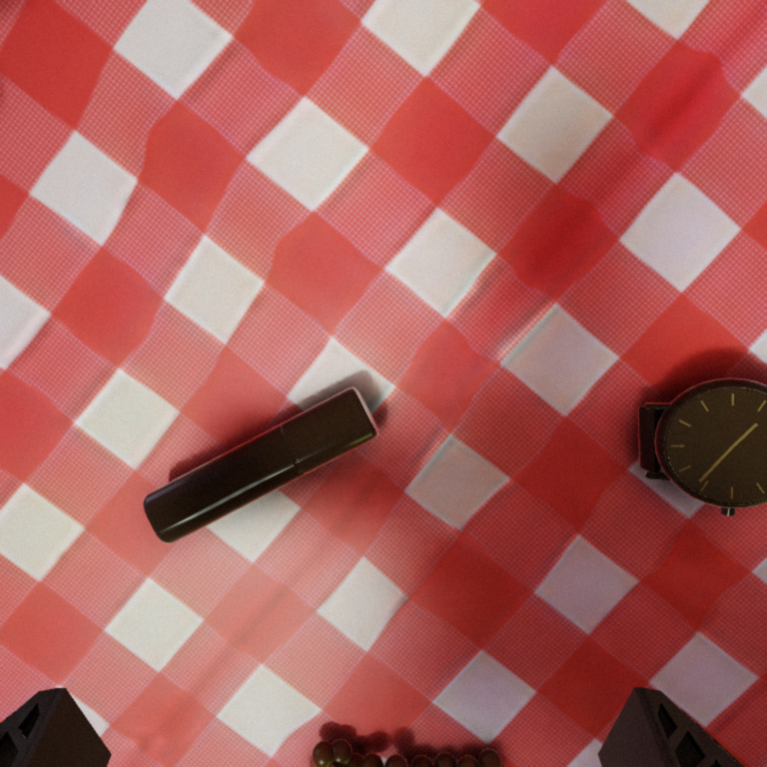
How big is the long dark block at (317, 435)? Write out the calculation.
Physical size ≈ 2.7 cm
Edge pixels: (289, 450), (368, 409)
Apparent size = √((368 - 289)² + (450 - 409)²) = 89 px
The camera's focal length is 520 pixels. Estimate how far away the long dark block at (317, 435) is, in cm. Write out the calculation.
Distance = focal length · physical size / apparent size = 520 · 2.7 / 89 = 15.8 cm
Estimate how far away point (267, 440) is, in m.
0.155
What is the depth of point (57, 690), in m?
0.088
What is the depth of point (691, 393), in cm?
14.7
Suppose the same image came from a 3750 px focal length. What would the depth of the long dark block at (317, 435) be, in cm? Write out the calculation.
Distance = focal length · physical size / apparent size = 3750 · 2.7 / 89 = 113.8 cm
